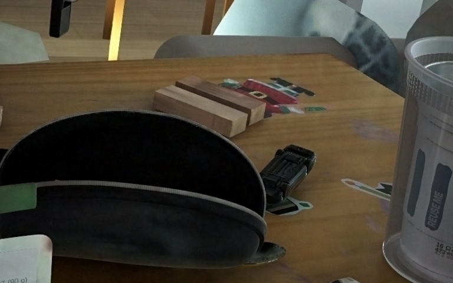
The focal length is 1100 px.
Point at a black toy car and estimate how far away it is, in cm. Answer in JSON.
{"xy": [278, 183], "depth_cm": 76.3}
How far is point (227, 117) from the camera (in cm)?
86.6
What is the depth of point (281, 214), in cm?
75.7
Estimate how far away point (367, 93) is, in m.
1.02
